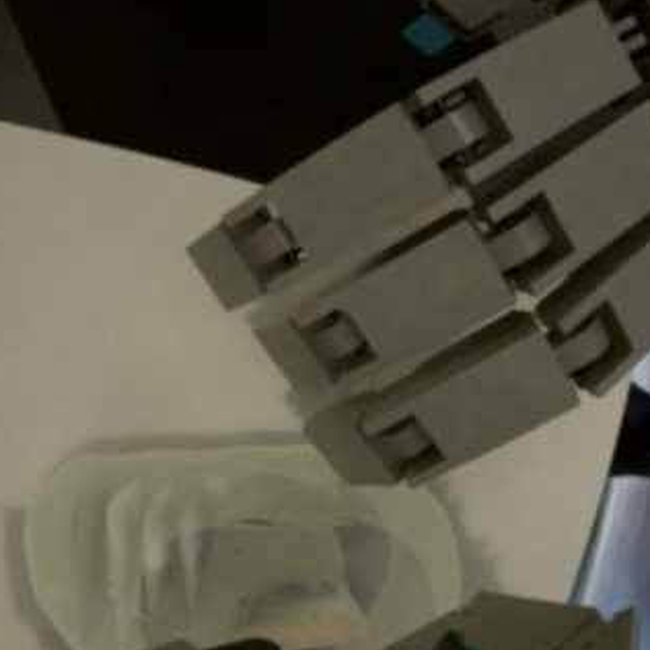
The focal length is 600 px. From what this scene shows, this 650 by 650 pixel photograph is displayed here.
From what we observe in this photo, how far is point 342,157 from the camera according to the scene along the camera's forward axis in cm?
14.5

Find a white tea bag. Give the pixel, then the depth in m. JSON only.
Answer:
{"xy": [311, 614], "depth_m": 0.208}

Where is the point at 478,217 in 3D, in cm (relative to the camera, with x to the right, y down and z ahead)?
(3.9, -2.8, 15.0)

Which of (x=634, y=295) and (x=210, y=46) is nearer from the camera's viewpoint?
(x=634, y=295)

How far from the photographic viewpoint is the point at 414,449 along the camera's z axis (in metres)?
0.170

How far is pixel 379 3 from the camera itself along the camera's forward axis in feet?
2.172

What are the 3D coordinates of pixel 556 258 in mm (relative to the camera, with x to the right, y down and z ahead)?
(61, -18, 149)

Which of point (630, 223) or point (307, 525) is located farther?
point (307, 525)

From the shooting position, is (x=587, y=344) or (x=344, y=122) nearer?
(x=587, y=344)

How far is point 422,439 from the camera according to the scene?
0.170 metres

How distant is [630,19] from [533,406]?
114mm

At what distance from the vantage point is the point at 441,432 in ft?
0.537

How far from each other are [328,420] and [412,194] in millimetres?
79

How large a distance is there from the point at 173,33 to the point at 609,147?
629mm

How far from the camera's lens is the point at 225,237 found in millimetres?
165

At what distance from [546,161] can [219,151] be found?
538 mm

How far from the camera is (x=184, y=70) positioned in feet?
2.085

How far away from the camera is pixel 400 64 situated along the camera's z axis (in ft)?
2.167
